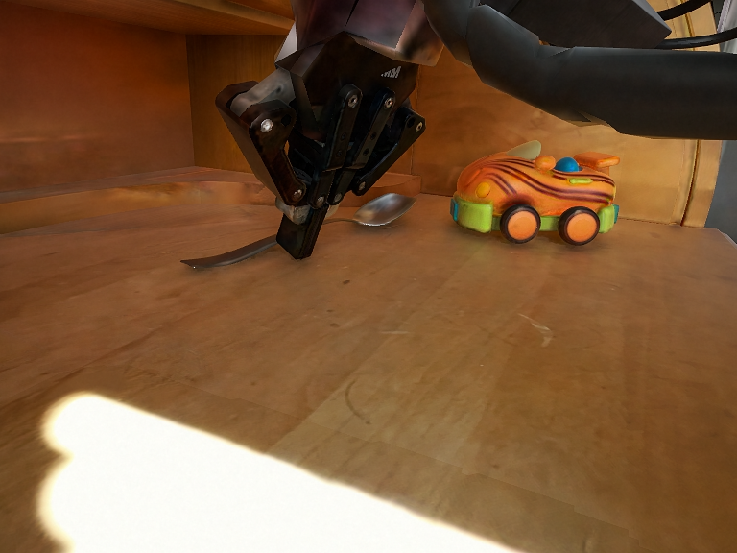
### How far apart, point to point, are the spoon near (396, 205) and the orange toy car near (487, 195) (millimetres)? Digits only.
83

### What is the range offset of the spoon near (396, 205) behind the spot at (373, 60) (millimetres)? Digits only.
184

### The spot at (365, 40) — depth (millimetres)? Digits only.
197

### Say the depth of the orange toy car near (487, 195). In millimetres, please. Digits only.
352

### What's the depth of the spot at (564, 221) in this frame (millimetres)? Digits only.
345

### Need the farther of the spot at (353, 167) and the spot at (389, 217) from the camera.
spot at (389, 217)

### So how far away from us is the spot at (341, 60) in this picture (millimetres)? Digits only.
210

